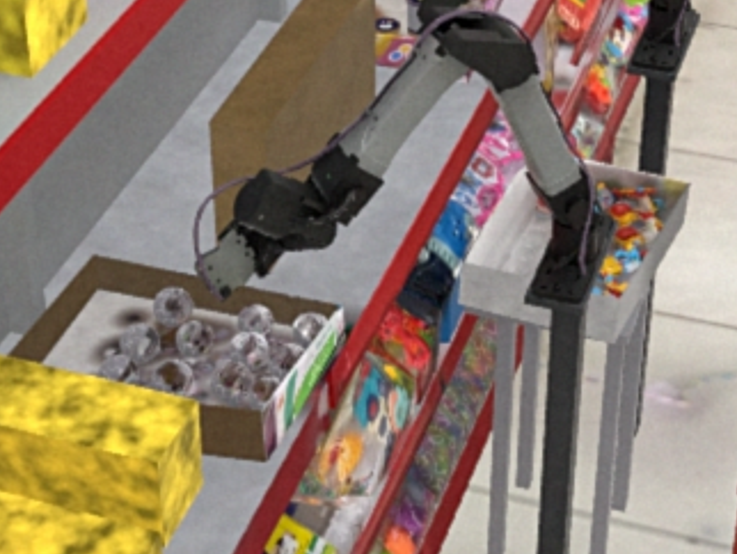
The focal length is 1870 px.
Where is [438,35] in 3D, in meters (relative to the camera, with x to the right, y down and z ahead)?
(0.084, -0.291, 2.251)

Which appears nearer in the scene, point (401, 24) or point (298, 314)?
point (298, 314)

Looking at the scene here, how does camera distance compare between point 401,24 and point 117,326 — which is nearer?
point 117,326

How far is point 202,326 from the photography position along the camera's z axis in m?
2.40

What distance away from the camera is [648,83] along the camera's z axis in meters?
3.04

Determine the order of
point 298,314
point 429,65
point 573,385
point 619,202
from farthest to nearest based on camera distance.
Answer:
point 619,202
point 573,385
point 298,314
point 429,65

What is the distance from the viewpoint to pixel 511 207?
9.883ft

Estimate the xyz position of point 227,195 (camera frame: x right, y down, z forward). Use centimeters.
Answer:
(-18.9, -10.9, 251.7)

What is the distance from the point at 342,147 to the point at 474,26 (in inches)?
8.72

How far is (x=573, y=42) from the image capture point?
3.69 m

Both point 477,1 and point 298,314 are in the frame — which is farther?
point 477,1

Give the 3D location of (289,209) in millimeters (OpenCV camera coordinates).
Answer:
(-96, -82, 2284)

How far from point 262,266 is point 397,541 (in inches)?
30.56

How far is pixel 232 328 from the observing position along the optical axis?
246.9cm

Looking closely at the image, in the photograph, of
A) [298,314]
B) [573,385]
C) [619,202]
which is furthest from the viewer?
[619,202]

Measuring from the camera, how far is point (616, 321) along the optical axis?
2.77m

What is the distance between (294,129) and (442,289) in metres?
0.53

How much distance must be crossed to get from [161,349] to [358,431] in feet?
1.28

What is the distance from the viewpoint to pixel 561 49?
12.182 feet

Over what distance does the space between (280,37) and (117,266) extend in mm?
399

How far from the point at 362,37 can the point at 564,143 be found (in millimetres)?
470

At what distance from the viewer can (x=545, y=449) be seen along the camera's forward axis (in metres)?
2.74

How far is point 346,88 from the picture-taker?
271.8 cm
